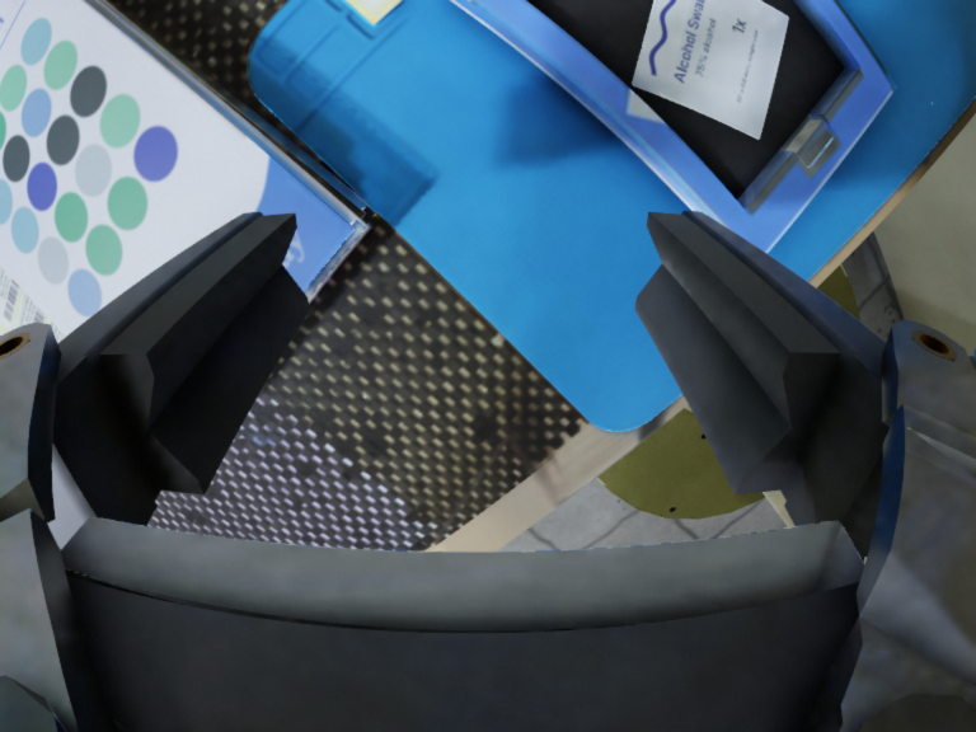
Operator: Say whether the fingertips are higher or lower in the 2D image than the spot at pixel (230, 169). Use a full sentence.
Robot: The fingertips are lower in the 2D image.
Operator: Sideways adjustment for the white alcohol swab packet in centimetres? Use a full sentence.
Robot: For the fingers to line up with the white alcohol swab packet, the hand should shift 8.5 cm right.
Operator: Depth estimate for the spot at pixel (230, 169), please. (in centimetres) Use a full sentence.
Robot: The spot at pixel (230, 169) appears at a camera distance of 12.7 cm.
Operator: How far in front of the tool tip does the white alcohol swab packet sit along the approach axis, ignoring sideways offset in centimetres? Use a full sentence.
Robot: Ignoring sideways offset, the white alcohol swab packet is ahead of the fingertips along the gripper's axis by 6.5 cm.
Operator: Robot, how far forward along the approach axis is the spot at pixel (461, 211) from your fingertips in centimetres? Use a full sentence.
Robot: The along-axis distance from the fingertips to the spot at pixel (461, 211) works out to 6.3 cm.
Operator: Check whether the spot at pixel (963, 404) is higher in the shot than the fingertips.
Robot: No.
